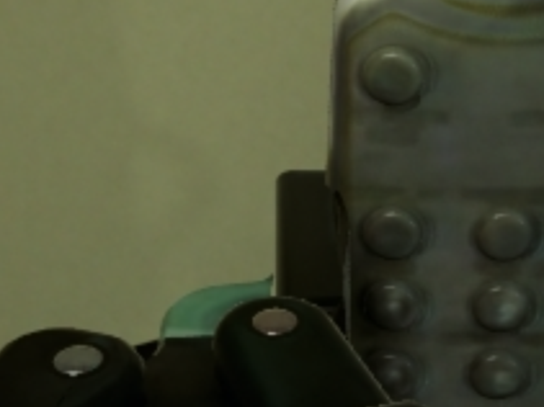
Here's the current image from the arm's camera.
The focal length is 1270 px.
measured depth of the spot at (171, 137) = 250 mm
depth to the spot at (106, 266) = 267 mm
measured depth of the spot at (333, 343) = 119 mm
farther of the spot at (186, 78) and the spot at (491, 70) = The spot at (186, 78)
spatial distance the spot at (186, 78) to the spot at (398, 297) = 95 mm
